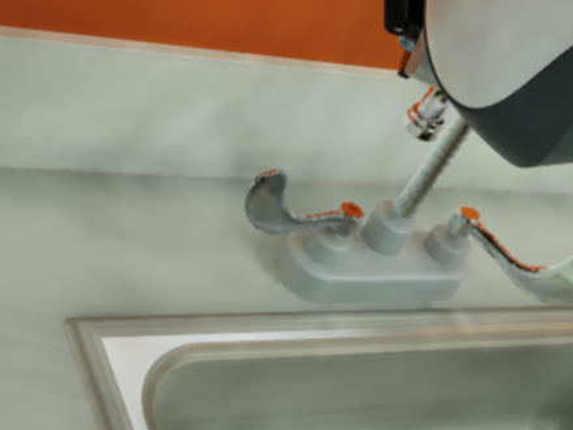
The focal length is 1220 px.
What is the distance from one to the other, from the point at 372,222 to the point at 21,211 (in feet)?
0.773

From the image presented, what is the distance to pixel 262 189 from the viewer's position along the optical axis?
71.7 centimetres

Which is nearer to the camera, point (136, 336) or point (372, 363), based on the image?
point (136, 336)

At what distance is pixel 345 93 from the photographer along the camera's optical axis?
0.859 meters

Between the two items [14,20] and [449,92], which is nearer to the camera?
[449,92]

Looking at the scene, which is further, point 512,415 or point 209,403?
point 512,415

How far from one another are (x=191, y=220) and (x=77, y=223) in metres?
0.084

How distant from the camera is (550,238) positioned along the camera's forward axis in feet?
3.282

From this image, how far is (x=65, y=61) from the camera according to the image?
2.432ft

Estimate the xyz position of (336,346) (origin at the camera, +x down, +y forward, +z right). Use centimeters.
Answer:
(8.6, 79.6, 3.3)

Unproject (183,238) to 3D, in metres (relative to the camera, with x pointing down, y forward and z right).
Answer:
(0.016, 0.810, -0.068)

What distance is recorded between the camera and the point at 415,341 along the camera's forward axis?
83.2 centimetres

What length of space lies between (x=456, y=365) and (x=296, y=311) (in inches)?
5.52

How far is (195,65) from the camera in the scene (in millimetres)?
784

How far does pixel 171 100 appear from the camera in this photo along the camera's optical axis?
0.799 m

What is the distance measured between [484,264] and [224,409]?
0.254 m

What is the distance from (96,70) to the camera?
75.6 cm
